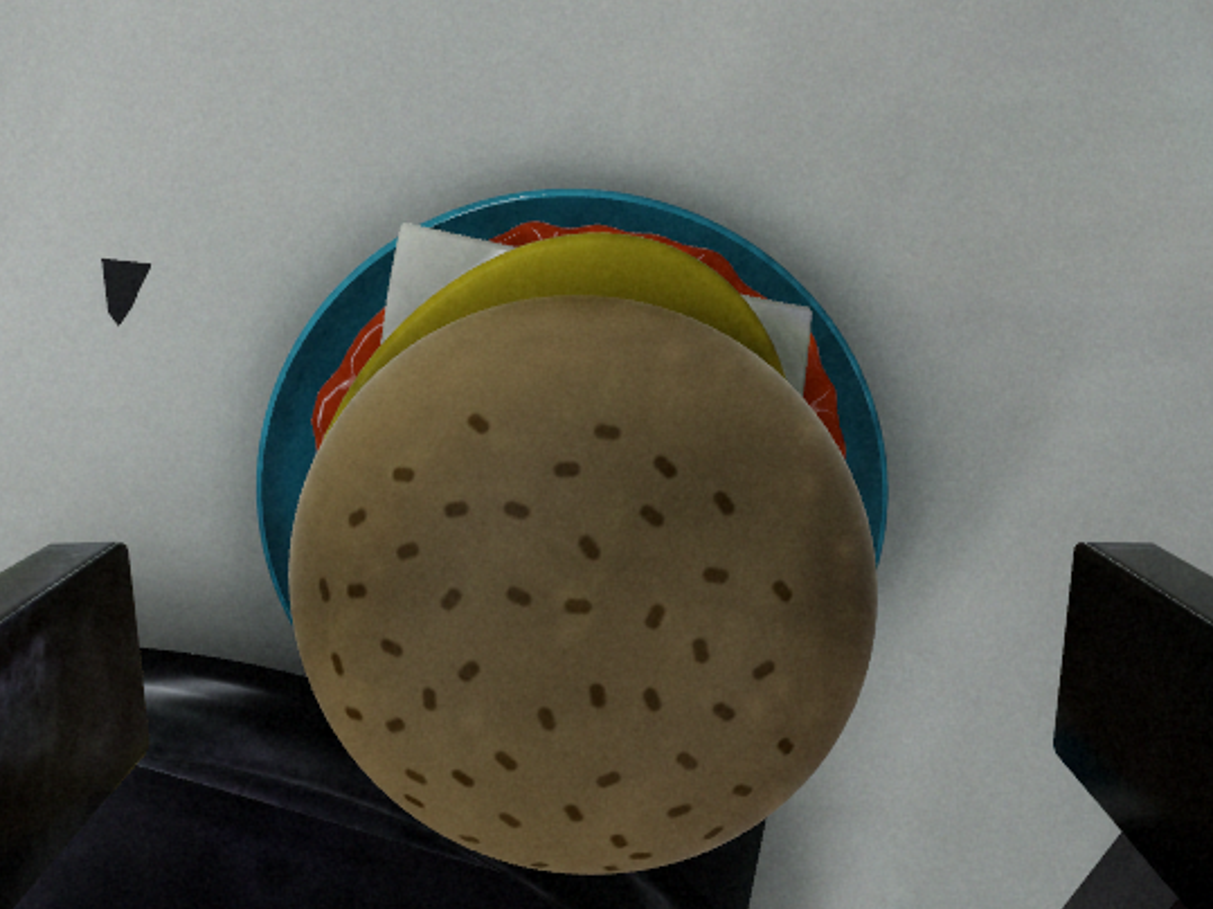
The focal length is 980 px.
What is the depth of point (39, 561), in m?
0.08
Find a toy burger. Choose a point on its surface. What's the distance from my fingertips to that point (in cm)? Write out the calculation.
Where the fingertips would meet: pixel (600, 594), depth: about 10.4 cm
Toy burger: pixel (631, 691), depth: about 9.6 cm
Ahead = object depth - fingertip depth = 9.6 - 10.4 = -0.8 cm
Right of the fingertips: about 0.3 cm
Down from the fingertips: about 0.8 cm
Distance = sqrt(ahead^2 + right^2 + down^2) = sqrt((-0.8)^2 + 0.3^2 + 0.8^2) = 1.2 cm
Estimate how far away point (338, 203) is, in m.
0.15
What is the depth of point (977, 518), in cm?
16.8
